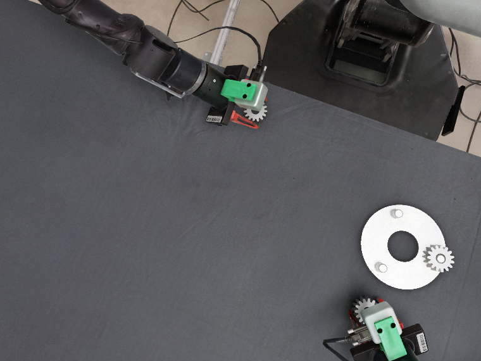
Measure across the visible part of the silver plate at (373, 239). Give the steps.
Physical size ≈ 13.7 cm
Opposite edges: (393, 286), (410, 206)
Size in pixels = √((410 - 393)² + (286 - 206)²) = 82 px
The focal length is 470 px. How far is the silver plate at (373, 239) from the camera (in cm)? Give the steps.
Depth = focal length × physical size / size in pixels = 470 × 13.7 / 82 = 78.5 cm
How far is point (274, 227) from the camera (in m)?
0.824
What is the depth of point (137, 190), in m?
0.866
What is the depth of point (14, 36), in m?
0.972
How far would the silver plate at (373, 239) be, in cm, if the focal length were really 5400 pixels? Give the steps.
Depth = focal length × physical size / size in pixels = 5400 × 13.7 / 82 = 902.2 cm
